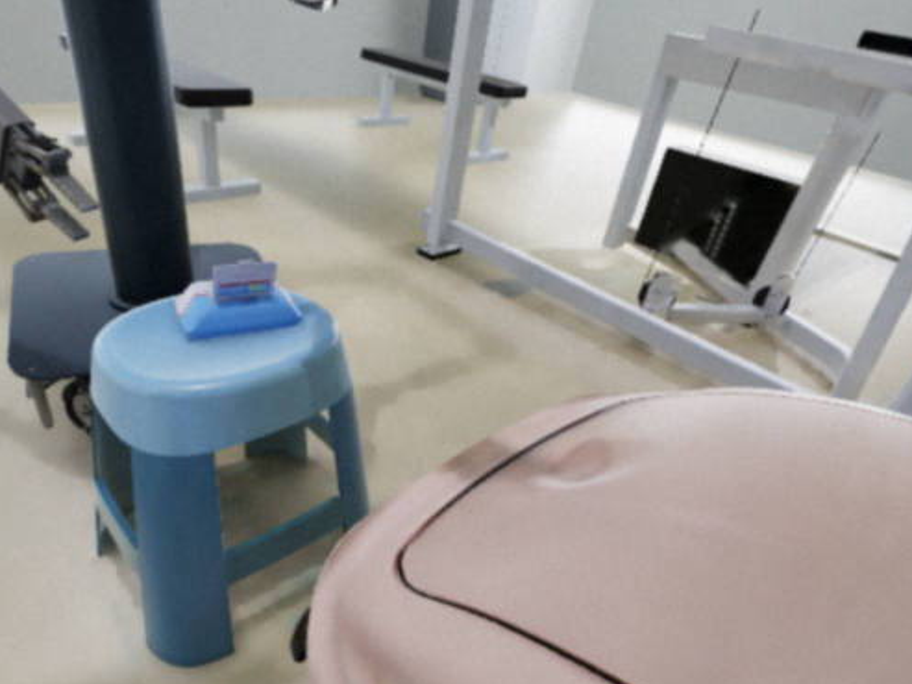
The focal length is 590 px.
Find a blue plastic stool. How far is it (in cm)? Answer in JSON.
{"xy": [265, 398], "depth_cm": 76.0}
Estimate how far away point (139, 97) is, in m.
0.984
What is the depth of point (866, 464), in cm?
37.2
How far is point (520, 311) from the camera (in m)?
2.008
